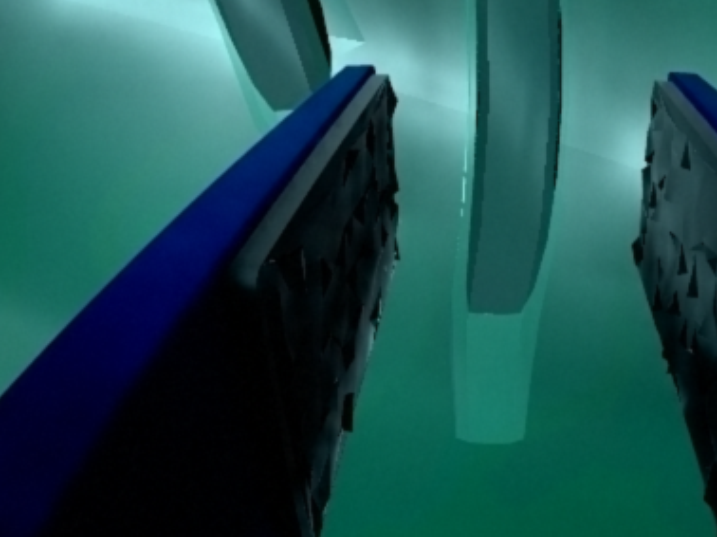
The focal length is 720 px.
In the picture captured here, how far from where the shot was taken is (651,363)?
0.639ft

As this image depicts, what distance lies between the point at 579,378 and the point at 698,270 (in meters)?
0.148

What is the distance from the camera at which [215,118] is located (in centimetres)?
19.9

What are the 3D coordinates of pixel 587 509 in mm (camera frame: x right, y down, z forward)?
(70, 78, 212)

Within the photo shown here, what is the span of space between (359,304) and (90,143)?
0.167 m

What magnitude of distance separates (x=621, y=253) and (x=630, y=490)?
7.8 centimetres

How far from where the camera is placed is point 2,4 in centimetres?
20.3

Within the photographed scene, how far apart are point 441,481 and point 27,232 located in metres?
0.155

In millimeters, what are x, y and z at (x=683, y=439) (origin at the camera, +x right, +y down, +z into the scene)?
(97, 54, 199)

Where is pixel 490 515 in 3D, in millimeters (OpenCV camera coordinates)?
(40, 79, 218)

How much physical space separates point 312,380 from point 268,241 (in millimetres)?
12

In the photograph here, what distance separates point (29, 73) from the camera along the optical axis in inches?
8.15

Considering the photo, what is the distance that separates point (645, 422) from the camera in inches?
7.88

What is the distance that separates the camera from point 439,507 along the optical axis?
0.724 feet

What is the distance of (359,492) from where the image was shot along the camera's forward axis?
0.735 feet

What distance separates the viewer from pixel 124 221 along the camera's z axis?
21.3 centimetres

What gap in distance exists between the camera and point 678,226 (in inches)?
2.60

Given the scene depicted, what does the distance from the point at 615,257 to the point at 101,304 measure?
0.173m
